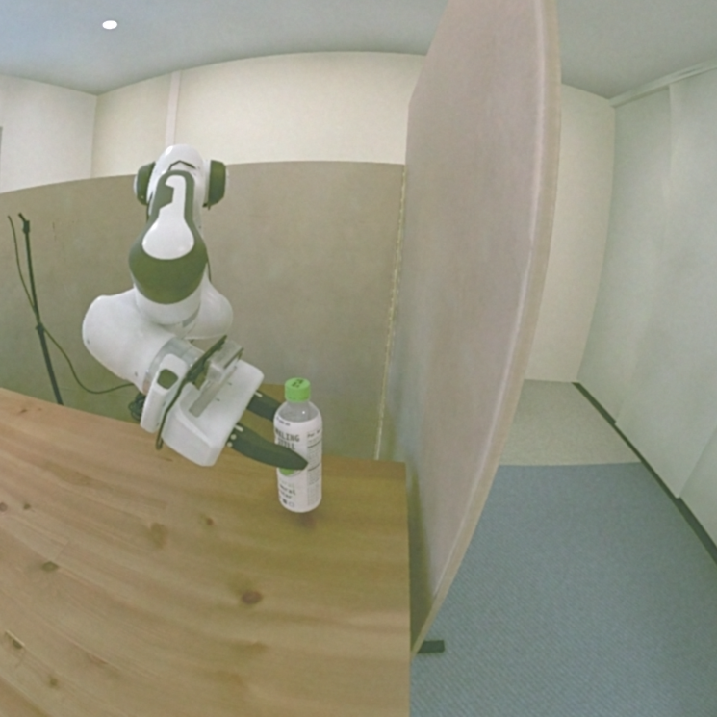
The camera is separated from the point at <350, 172> by 41.5 in.
The z-distance from the camera to the point at <63, 456> is 20.7 in.
Between the white water bottle near <294, 430> and the point at <477, 500>, the one closer to the camera is the point at <477, 500>.
Comparing the point at <526, 576> and the point at <425, 283>, the more distant object is the point at <526, 576>.
The distance between the lens and the point at <471, 700> is 26.4 in.
